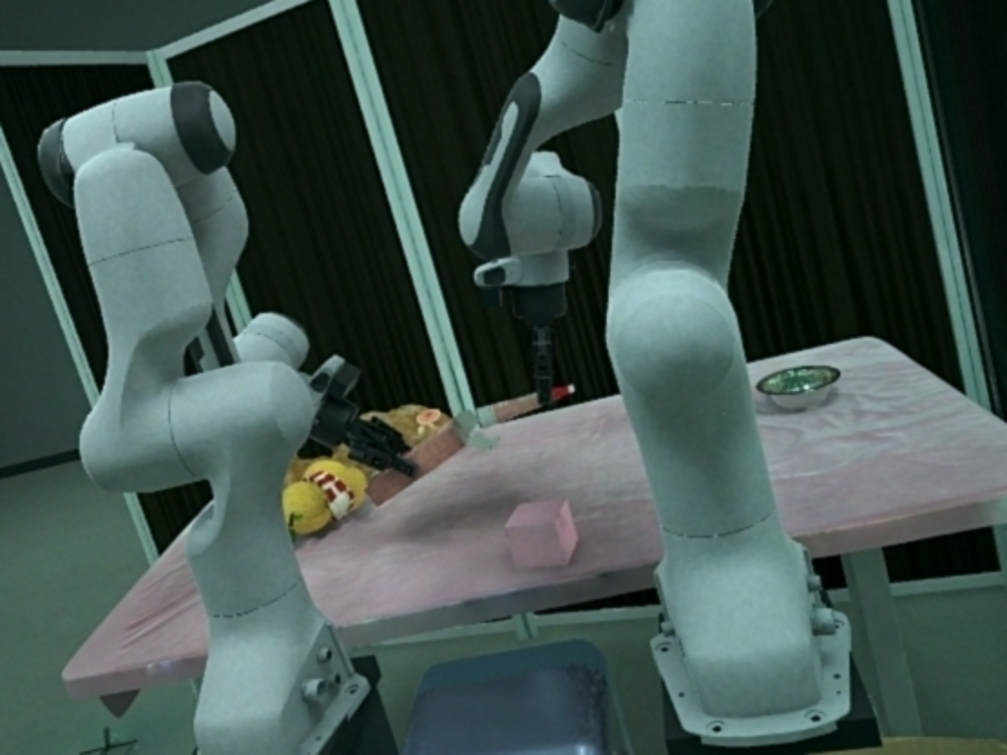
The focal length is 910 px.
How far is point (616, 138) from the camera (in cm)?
204.5
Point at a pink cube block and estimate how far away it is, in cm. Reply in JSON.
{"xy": [546, 524], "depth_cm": 118.7}
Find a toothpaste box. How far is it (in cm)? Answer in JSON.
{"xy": [457, 437], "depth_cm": 133.1}
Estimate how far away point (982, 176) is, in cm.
192.6
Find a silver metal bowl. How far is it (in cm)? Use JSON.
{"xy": [812, 391], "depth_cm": 145.6}
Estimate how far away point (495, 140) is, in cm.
107.5
